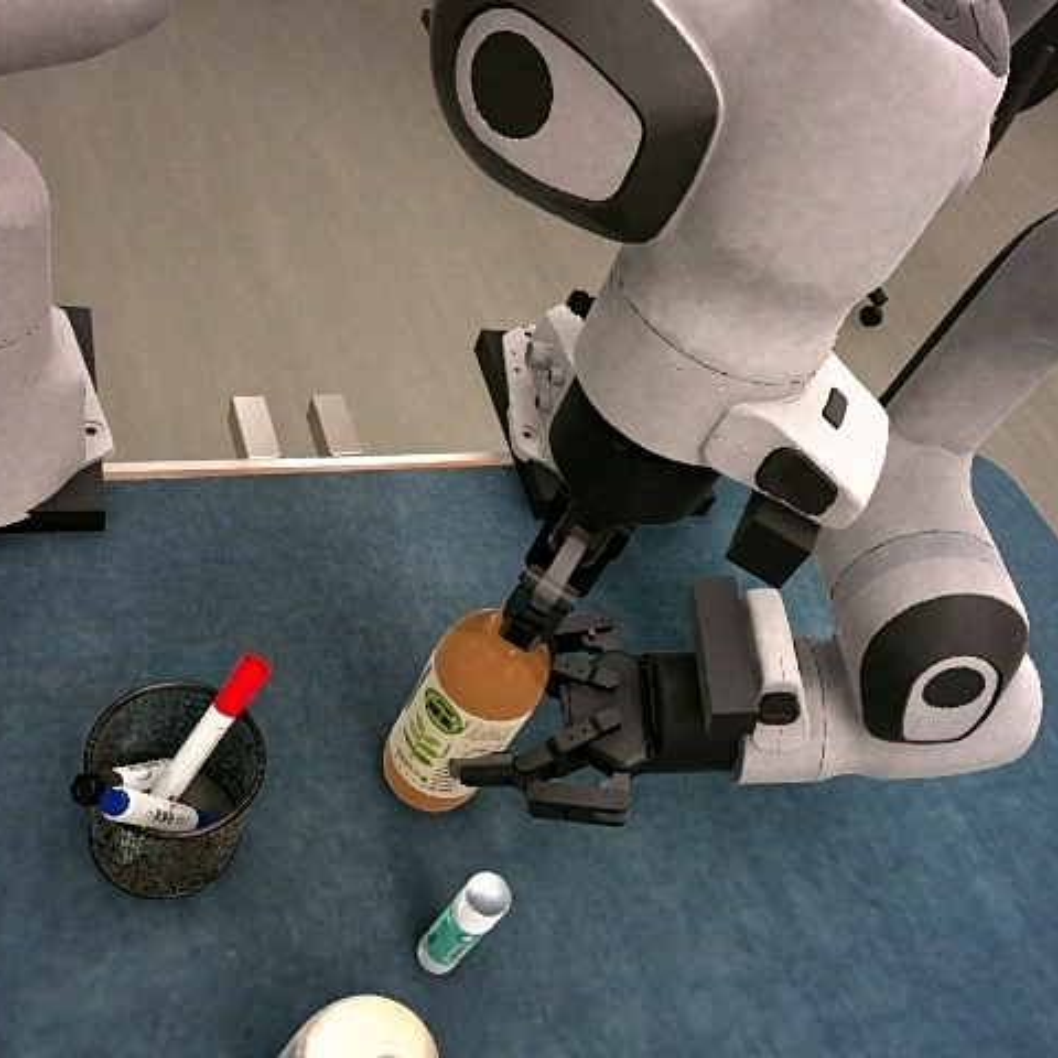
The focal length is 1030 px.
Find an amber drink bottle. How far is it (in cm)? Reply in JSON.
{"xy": [448, 710], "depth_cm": 57.7}
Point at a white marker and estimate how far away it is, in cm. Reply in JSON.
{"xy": [131, 812], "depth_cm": 47.6}
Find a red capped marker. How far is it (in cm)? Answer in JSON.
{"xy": [168, 787], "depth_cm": 55.9}
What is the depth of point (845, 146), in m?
0.298
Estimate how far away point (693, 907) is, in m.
0.690
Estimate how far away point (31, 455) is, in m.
0.660
